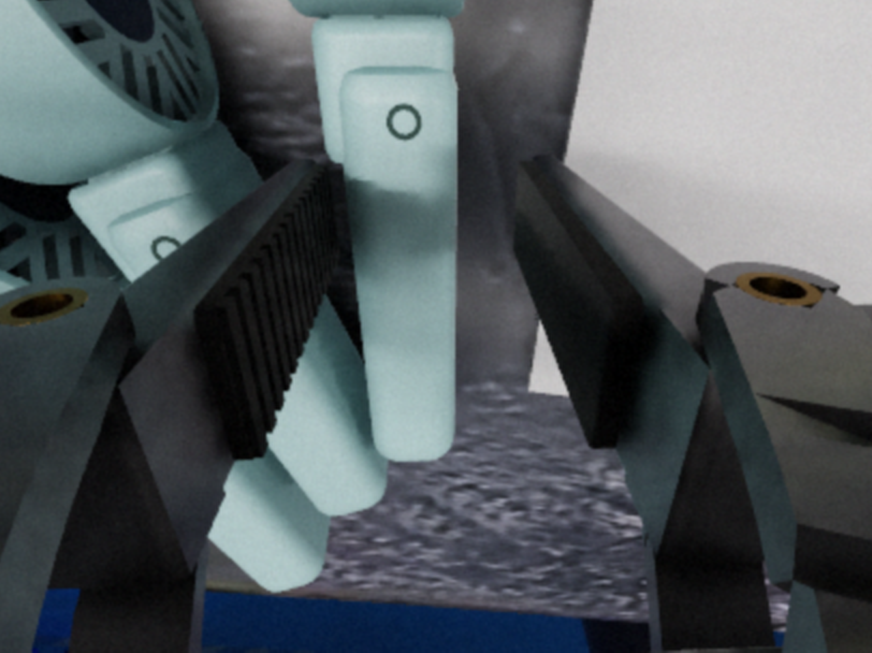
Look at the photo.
Prompt: Sighting down the gripper, is the point at [550, 33] within 30 mm of that line?
Options: Yes | No
Response: No

Prompt: Lateral shift needed to align the end effector with the point at [553, 108]?
Options: left: 36 mm | right: 36 mm
Response: right: 36 mm

Prompt: In the wrist camera image, what side-to-side and up-down translation aligns the tool tip with the point at [381, 600]?
Options: left: 26 mm and up: 205 mm | right: 26 mm and down: 205 mm | right: 26 mm and up: 205 mm | left: 26 mm and down: 205 mm
Response: left: 26 mm and down: 205 mm

Prompt: How far is it, along the gripper's heading, from the fingertips to the point at [381, 600]?
Options: 27 mm | 17 mm | 43 mm
Response: 43 mm

Prompt: tcp to the point at [550, 33] along the approach axis, how far
Options: 9 mm | 98 mm | 21 mm | 45 mm
Response: 45 mm

